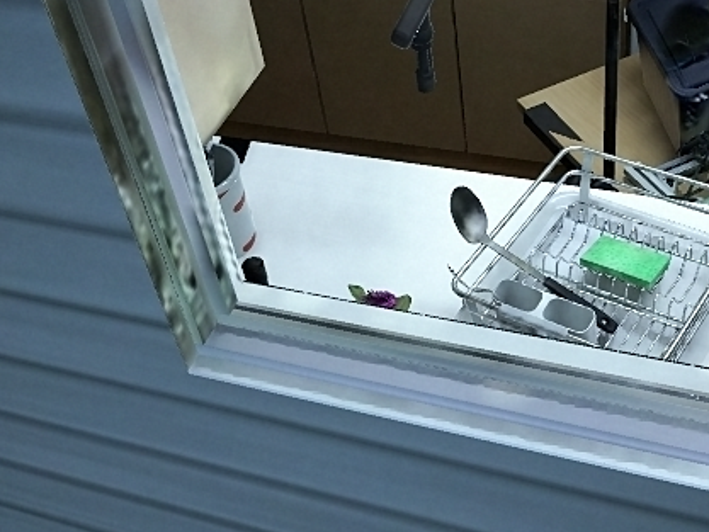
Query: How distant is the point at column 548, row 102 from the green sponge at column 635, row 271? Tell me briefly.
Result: ~0.84 metres
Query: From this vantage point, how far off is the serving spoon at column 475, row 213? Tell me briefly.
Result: The serving spoon at column 475, row 213 sits about 1.67 metres away.
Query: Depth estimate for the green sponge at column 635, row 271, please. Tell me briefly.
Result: Roughly 1.67 metres.
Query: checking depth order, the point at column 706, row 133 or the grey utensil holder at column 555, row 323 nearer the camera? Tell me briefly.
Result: Going with the grey utensil holder at column 555, row 323.
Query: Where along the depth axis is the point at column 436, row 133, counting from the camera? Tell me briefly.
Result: It's roughly 3.29 metres from the lens.
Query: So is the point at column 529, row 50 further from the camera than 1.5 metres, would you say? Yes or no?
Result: yes
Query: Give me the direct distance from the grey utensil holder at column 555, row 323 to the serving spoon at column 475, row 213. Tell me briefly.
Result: They're about 0.24 metres apart.
